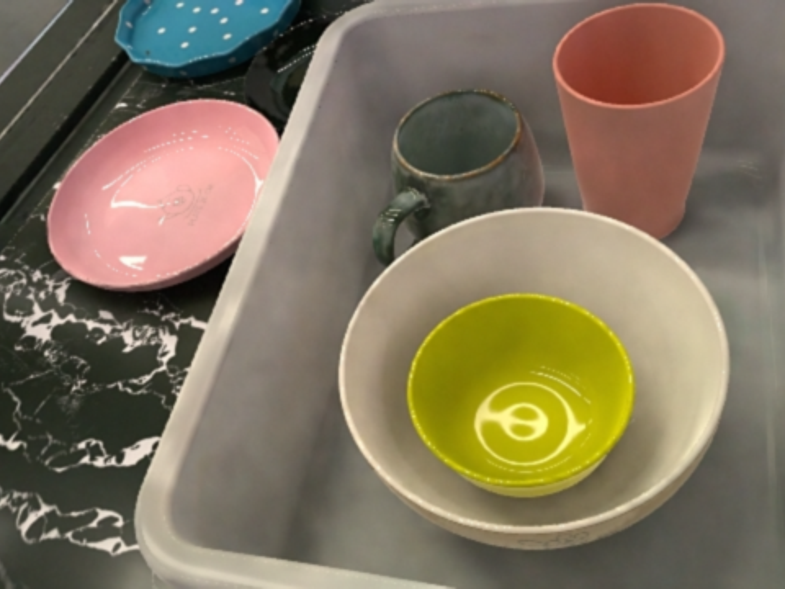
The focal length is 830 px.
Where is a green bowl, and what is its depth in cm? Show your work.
Location: (525, 395)
Opposite edges: (436, 327), (606, 454)
Span in pixels = sqrt((606 - 436)**2 + (454 - 327)**2) = 212 px
Physical span ~ 11.4 cm
Distance = focal length * physical span / span in pixels = 830 * 11.4 / 212 = 44.6 cm
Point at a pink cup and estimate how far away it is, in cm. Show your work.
Location: (663, 53)
Opposite edges: (559, 94), (704, 132)
Span in pixels = sqrt((704 - 559)**2 + (132 - 94)**2) = 150 px
Physical span ~ 8.3 cm
Distance = focal length * physical span / span in pixels = 830 * 8.3 / 150 = 45.9 cm
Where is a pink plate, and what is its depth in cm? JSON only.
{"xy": [211, 179], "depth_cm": 68.4}
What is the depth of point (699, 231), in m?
0.529
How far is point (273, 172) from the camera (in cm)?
48.3
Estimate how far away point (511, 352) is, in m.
0.480
